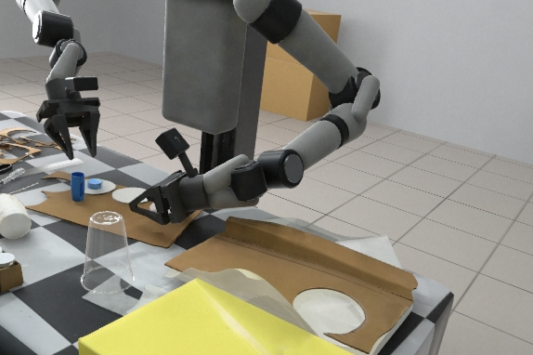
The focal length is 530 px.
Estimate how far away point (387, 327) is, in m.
0.676
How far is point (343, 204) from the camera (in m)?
2.219
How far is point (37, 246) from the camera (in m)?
0.807
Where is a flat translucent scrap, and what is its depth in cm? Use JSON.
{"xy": [122, 306], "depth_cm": 69.2}
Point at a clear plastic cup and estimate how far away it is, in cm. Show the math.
Position in the image: (108, 249)
Opposite edges: (105, 294), (117, 212)
Span in pixels = sqrt((117 - 105)^2 + (294 - 212)^2) = 83 px
Real span ≈ 11.1 cm
Depth = focal length * real span / span in pixels = 530 * 11.1 / 83 = 70.9 cm
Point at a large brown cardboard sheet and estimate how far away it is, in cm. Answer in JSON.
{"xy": [303, 263], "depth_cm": 80.1}
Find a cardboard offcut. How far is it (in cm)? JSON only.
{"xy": [8, 161], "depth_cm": 109.1}
